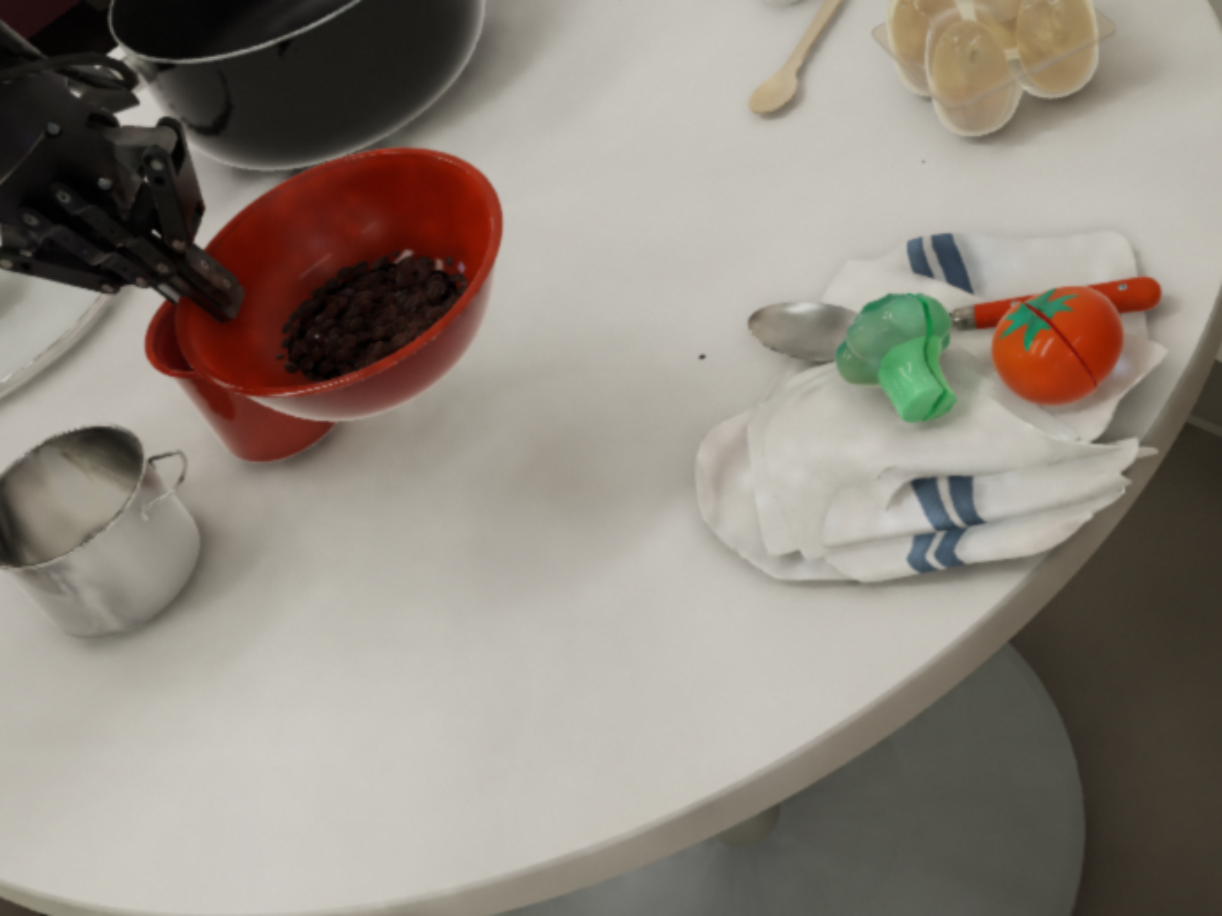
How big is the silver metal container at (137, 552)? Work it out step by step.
True span: about 11.3 cm
Edges: (7, 467), (185, 581)
Span in pixels = sqrt((185 - 7)^2 + (581 - 467)^2) = 211 px
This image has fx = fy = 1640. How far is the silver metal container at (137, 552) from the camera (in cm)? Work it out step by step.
Distance = focal length * true span / span in pixels = 1640 * 11.3 / 211 = 87.8 cm
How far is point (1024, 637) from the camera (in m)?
1.565
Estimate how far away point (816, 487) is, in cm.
74.0
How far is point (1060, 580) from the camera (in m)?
0.710
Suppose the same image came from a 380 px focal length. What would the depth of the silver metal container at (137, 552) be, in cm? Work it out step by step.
Distance = focal length * true span / span in pixels = 380 * 11.3 / 211 = 20.4 cm
